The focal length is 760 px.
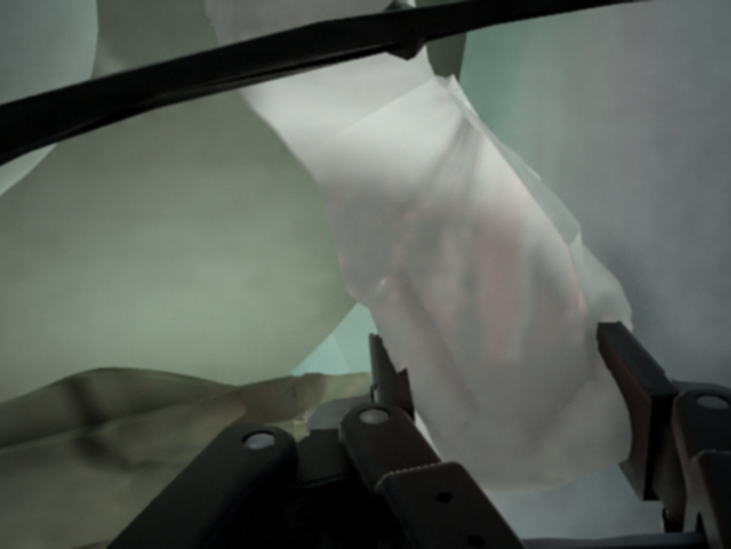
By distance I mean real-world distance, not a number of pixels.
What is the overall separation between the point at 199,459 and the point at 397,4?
7.0 centimetres

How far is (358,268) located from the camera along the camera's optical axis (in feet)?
0.490

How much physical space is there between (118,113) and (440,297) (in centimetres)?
8.6

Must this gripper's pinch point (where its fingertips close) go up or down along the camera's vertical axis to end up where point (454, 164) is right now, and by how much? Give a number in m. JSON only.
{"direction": "up", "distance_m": 0.042}

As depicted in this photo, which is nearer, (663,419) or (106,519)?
(663,419)

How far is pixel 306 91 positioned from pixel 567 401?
8.1 cm

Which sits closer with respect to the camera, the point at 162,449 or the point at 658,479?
the point at 658,479

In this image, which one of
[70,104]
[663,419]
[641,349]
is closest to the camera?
[70,104]

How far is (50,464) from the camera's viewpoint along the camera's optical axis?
219 millimetres

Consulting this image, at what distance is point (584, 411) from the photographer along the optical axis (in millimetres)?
151

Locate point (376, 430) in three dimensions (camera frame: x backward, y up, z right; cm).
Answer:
(-11.9, -2.4, 0.2)

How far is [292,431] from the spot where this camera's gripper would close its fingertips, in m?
0.108

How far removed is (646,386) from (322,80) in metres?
0.081

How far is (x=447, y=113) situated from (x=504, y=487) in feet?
0.251

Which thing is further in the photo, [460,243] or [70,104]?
[460,243]

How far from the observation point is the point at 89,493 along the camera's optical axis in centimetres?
22.6

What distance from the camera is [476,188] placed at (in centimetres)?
14.7

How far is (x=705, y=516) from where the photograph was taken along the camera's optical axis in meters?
0.096

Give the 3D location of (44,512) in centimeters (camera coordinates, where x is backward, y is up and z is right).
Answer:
(-22.5, -7.1, -9.5)

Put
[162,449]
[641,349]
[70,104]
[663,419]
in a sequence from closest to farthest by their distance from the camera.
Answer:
[70,104] < [663,419] < [641,349] < [162,449]

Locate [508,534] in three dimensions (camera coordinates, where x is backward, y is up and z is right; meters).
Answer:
(-0.088, -0.030, 0.017)

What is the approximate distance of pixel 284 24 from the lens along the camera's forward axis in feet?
0.457

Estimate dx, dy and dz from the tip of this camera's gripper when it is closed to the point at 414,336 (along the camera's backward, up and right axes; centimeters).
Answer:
(1.9, 0.8, -1.9)

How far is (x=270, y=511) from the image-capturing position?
4.51 inches

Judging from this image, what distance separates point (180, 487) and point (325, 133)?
6.8cm

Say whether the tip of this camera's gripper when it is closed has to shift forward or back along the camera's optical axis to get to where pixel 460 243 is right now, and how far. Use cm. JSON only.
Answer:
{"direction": "back", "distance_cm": 2.3}

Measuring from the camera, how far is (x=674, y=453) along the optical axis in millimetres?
127
